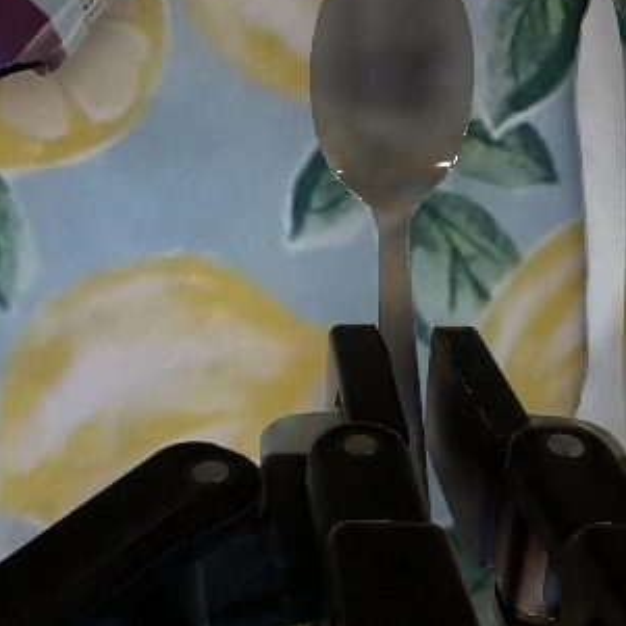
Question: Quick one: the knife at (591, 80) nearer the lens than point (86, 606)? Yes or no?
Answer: no

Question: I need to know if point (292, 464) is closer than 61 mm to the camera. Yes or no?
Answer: no

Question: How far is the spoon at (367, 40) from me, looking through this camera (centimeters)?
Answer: approximately 18.4 cm

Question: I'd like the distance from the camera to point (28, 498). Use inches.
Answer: approximately 9.3 in

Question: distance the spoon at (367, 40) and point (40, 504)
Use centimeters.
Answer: approximately 13.1 cm

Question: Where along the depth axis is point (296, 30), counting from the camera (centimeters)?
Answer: approximately 24.9 cm

